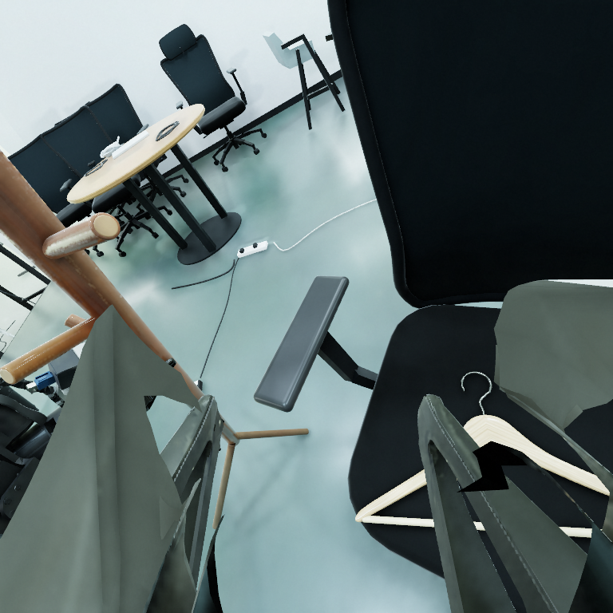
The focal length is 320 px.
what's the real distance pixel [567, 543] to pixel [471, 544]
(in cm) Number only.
3.8
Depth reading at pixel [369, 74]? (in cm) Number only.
48.8
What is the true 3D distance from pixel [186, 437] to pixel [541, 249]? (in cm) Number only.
65.1
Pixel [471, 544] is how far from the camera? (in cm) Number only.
9.7
